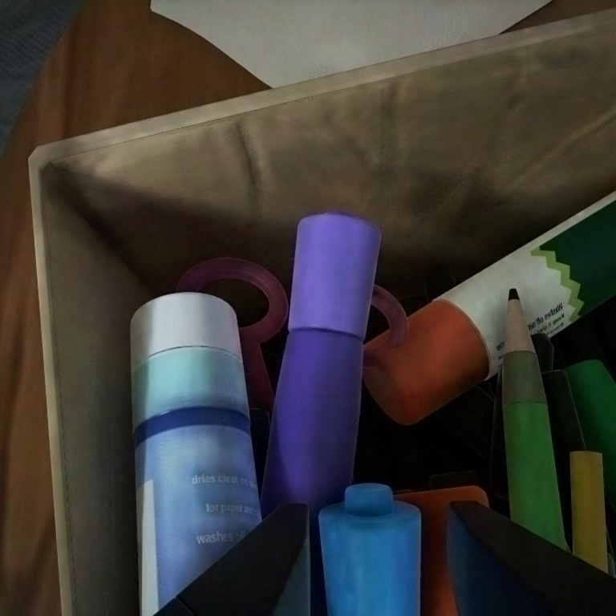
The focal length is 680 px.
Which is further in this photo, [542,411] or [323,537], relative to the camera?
[542,411]

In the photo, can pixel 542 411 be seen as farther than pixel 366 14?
No

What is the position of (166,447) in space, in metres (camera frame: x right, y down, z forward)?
(-0.025, 0.025, 0.120)

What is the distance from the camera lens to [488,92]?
14.4cm

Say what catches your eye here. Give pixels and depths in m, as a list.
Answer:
- green pencil (524,476): 0.134 m
- yellow pencil (589,520): 0.132 m

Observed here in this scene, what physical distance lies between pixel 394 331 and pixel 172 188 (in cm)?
5.9

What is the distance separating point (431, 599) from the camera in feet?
0.41

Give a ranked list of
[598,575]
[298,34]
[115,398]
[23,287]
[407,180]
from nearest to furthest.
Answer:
[598,575] → [115,398] → [407,180] → [23,287] → [298,34]

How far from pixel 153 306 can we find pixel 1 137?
74.1 centimetres

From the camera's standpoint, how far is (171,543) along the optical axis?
111 millimetres

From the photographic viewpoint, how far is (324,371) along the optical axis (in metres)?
0.13

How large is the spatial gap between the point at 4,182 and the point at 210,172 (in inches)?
5.80

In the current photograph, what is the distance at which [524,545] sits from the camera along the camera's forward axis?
3.22 inches

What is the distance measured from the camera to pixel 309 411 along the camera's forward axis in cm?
12.8

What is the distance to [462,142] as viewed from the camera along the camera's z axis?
0.516 feet

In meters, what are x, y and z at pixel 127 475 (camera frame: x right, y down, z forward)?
(-0.035, 0.033, 0.134)

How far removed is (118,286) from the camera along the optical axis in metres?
0.16

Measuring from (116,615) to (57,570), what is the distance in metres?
0.11
